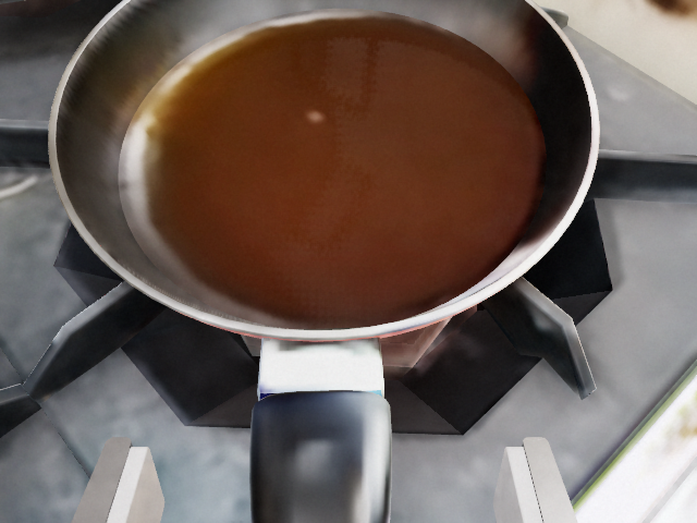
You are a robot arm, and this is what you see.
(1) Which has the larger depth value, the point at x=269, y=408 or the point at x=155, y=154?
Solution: The point at x=155, y=154 is farther.
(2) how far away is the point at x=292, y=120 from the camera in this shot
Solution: Around 0.253m.
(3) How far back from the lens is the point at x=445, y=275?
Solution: It's about 0.213m away.
